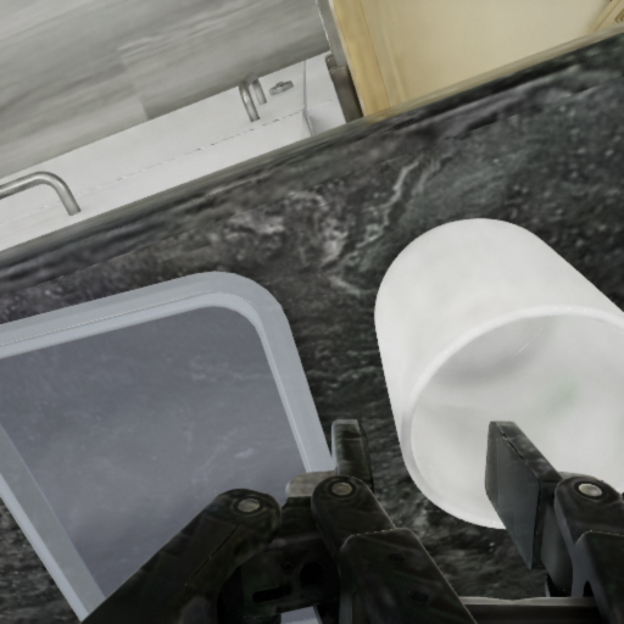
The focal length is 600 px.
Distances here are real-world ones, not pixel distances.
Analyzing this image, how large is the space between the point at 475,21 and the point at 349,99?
0.10 meters

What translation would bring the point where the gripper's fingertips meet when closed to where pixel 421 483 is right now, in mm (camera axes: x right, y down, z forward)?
(2, 12, 10)

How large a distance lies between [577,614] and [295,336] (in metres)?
0.18

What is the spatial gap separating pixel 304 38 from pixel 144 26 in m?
0.26

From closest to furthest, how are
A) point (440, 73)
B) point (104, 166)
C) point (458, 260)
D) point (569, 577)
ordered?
point (569, 577) → point (458, 260) → point (440, 73) → point (104, 166)

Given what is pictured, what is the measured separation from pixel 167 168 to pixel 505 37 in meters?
0.22

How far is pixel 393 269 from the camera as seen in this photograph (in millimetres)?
228

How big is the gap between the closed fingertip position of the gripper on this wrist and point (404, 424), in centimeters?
0.9

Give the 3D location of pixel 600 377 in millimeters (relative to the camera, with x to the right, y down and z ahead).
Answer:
(99, 22, 207)

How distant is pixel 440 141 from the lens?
0.737ft

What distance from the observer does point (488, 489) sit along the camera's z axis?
6.57 inches

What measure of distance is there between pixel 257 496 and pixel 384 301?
4.61 inches

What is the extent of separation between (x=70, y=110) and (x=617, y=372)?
1066 millimetres

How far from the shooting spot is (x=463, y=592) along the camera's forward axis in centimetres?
32.9

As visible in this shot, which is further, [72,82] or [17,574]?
[72,82]

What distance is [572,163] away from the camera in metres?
0.23

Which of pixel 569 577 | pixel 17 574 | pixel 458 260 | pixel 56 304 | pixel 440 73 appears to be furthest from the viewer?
pixel 440 73

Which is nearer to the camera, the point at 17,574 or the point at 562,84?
the point at 562,84

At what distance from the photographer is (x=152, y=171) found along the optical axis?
1.364 ft

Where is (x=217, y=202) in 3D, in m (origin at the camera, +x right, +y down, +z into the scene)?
(-0.037, -0.043, 0.235)

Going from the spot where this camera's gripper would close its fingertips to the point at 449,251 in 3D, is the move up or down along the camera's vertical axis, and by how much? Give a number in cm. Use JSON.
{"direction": "up", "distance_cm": 5.9}

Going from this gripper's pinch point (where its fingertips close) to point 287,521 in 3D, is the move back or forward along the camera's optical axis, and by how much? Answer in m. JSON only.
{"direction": "back", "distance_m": 0.049}

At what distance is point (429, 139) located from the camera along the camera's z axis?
8.83 inches

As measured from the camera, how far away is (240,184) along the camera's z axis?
0.23 metres

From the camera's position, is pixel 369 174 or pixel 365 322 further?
pixel 365 322

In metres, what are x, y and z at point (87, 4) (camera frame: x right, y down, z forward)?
(-0.365, -0.499, 0.980)

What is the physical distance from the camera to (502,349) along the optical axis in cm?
25.5
